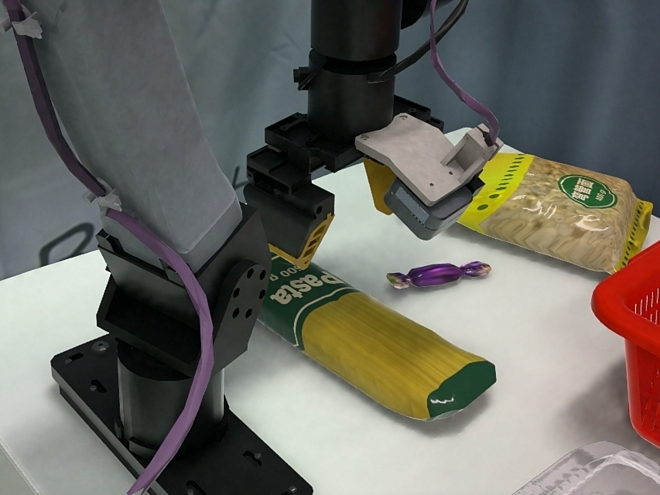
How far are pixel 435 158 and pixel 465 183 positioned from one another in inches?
0.99

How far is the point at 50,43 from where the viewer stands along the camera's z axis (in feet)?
1.264

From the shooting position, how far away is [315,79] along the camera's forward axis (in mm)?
599

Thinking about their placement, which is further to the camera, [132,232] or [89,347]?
[89,347]

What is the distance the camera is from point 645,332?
1.833ft

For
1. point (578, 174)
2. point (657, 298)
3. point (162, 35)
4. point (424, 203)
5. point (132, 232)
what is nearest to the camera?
point (162, 35)

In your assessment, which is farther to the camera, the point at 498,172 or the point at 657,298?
the point at 498,172

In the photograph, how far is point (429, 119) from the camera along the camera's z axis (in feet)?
2.130

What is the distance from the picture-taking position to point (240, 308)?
1.697 feet

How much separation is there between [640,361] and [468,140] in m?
0.175

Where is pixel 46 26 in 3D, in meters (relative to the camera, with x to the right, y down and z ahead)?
(-0.114, -0.089, 0.377)

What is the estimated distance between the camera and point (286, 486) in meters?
0.540

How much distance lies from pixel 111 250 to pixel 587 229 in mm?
436

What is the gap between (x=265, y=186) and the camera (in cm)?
62.3

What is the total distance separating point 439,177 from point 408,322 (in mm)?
134

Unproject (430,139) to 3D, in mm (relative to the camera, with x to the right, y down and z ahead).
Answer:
(65, -69, 607)

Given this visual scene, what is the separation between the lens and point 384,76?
0.575 meters

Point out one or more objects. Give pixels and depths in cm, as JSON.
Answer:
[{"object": "purple wrapped candy", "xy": [401, 281], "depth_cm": 74.9}, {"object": "yellow spaghetti package", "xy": [394, 347], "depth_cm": 65.1}]
